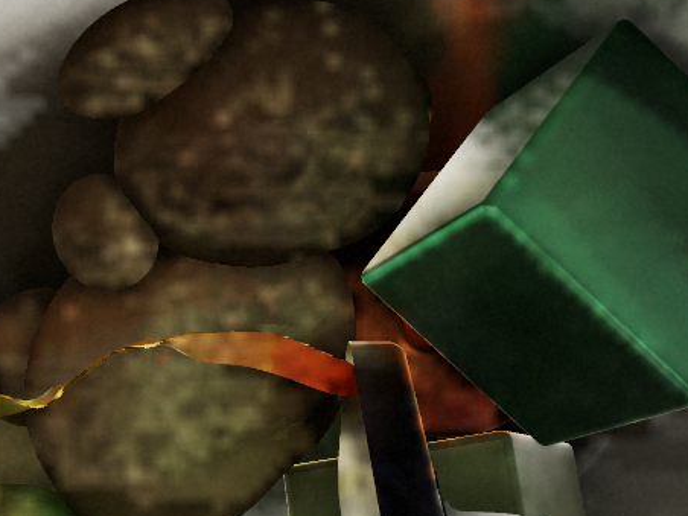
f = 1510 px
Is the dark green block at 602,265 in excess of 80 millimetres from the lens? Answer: yes
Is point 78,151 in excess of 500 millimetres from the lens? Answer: no
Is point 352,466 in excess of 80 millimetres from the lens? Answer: yes
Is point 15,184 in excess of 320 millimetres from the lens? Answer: no
